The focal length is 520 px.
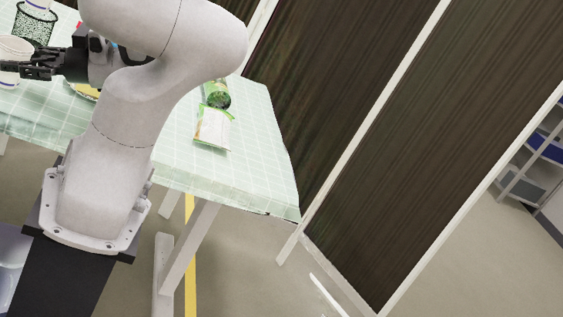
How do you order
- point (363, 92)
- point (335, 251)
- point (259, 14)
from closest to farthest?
point (259, 14)
point (363, 92)
point (335, 251)

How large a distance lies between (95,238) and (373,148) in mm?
1319

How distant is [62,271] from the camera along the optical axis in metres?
0.917

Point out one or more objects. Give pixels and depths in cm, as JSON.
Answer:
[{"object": "black mesh pen holder", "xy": [35, 45], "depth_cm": 121.9}, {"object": "green white packet", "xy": [219, 132], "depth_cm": 127.1}]

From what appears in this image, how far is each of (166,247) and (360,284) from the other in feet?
2.478

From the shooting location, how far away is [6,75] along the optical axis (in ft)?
3.436

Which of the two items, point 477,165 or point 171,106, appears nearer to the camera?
point 171,106

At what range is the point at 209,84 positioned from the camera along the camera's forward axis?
146.8 cm

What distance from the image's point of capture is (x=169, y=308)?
1.725m

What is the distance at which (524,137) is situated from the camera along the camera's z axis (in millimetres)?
1574

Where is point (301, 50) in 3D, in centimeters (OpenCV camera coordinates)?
(7.1, -38.5, 184.9)

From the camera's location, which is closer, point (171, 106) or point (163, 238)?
point (171, 106)

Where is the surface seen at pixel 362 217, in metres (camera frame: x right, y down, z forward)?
(0.310, 0.228, 1.984)

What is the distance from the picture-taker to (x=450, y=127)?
68.83 inches

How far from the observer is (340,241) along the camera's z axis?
2.055 meters

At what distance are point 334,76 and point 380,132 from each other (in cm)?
26.8

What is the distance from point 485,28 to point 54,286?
4.758ft

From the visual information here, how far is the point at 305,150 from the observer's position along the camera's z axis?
2032mm
